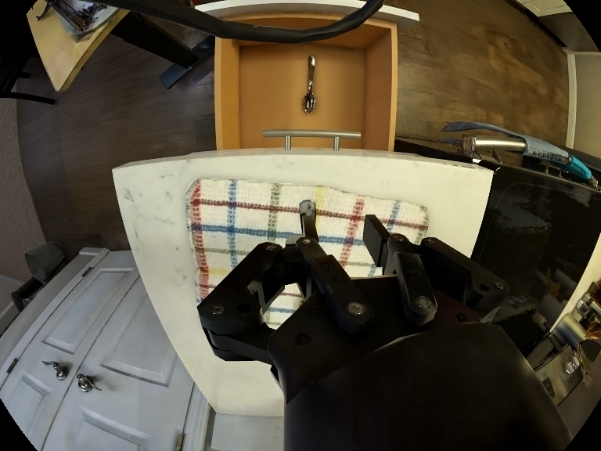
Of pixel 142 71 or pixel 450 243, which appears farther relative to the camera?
pixel 142 71

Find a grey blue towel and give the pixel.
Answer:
(545, 148)

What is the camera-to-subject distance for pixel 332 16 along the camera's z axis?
0.352 m

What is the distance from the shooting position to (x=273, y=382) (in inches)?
15.73

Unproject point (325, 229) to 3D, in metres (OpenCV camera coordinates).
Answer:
(0.028, 0.005, 0.259)

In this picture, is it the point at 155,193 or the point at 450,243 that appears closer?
the point at 155,193

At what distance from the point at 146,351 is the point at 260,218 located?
2.553 feet

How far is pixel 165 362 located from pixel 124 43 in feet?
5.011

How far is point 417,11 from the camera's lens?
78.3 centimetres

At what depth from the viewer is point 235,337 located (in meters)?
0.076

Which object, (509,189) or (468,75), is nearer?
(509,189)

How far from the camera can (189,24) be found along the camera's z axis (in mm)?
34

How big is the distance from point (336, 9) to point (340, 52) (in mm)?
218

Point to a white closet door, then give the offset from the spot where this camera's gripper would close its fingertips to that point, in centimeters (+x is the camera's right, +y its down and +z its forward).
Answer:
[106, 278], offset (-107.4, 28.4, 79.2)

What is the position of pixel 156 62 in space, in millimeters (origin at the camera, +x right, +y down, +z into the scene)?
(-721, -819, 847)

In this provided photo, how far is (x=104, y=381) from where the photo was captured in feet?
1.548

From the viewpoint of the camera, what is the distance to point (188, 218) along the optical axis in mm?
244

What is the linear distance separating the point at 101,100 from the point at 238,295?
1.538 meters

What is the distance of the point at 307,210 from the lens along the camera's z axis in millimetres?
246
